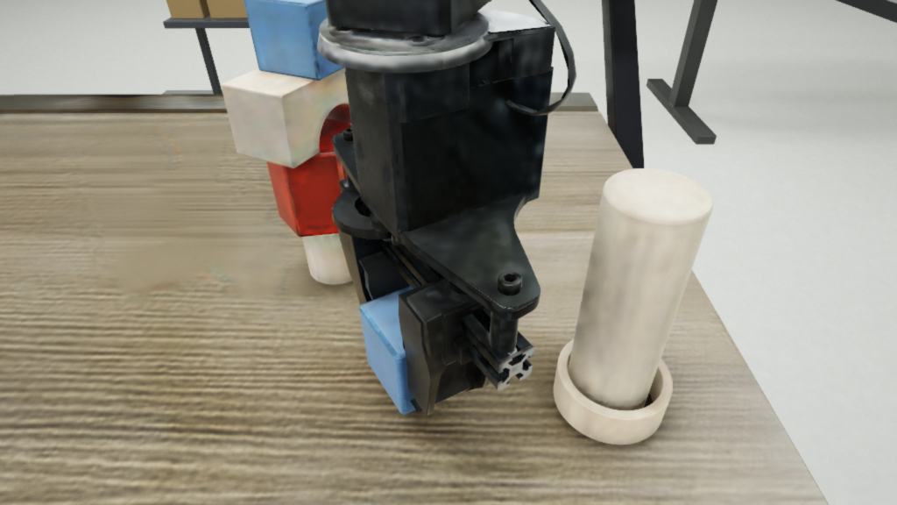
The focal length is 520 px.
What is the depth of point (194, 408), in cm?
19.8
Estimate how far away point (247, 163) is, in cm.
35.7
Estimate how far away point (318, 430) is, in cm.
19.0
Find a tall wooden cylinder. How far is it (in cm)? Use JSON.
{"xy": [620, 346], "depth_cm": 16.5}
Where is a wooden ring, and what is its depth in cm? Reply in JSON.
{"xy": [615, 432], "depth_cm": 17.9}
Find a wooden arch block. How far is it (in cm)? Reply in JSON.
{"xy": [271, 101], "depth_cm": 18.8}
